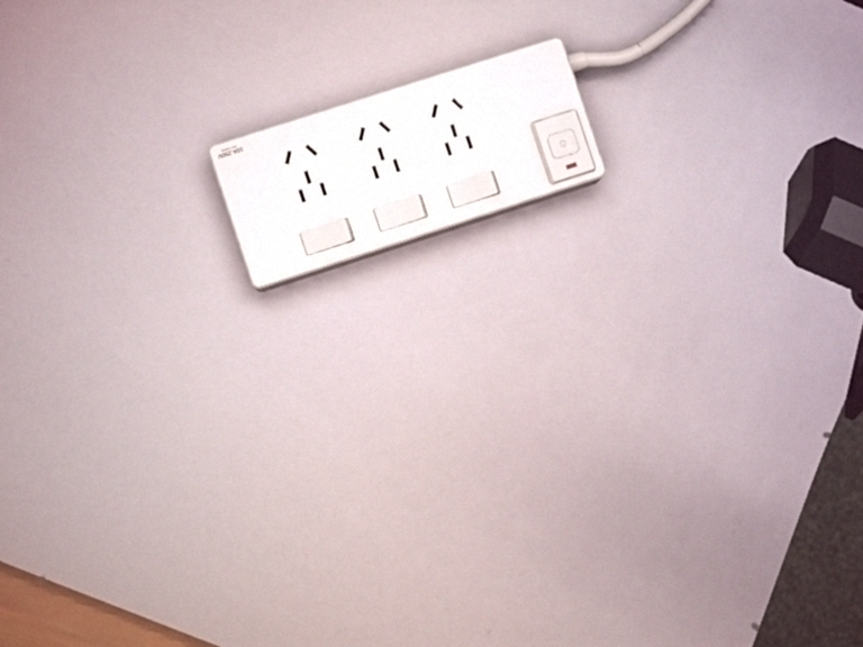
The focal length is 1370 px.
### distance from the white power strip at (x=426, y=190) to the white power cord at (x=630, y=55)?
0.148 m

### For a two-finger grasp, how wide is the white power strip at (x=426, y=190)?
0.089 m

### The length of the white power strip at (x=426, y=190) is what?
0.216 m

